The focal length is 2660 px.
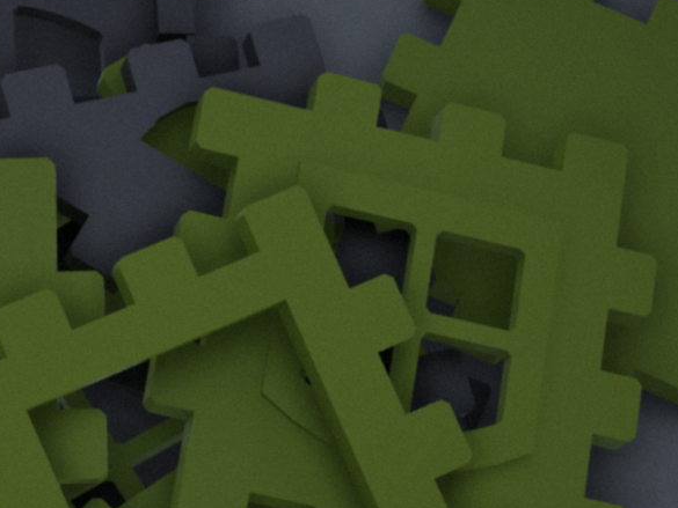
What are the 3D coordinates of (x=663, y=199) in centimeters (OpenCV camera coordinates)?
(3.8, -0.6, 31.6)

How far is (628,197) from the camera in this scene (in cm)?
31.5

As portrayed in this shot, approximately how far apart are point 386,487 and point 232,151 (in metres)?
0.041

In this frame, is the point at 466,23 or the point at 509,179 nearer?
the point at 509,179

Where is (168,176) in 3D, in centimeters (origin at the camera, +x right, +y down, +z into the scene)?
(-1.8, -0.8, 28.8)

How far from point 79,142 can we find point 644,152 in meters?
0.072

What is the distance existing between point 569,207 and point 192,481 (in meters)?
0.054

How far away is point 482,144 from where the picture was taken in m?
0.294

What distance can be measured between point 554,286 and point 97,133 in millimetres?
52

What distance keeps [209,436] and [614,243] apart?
52 millimetres

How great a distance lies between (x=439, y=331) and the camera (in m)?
0.285

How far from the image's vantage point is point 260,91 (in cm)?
29.3

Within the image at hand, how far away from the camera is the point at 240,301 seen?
0.274 m

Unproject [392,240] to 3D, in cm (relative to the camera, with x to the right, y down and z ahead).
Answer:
(0.6, -0.2, 29.2)

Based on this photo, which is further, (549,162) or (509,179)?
(549,162)

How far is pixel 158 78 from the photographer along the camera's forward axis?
291mm

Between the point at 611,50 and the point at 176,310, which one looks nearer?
the point at 176,310

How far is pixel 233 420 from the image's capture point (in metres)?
0.277

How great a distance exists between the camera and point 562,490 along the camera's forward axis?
285 millimetres

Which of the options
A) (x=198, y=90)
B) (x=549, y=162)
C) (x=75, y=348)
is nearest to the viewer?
(x=75, y=348)

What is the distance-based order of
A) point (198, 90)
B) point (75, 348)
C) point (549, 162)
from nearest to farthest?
point (75, 348) < point (198, 90) < point (549, 162)

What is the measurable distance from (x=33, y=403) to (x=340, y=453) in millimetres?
34

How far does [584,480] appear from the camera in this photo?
28.6 cm
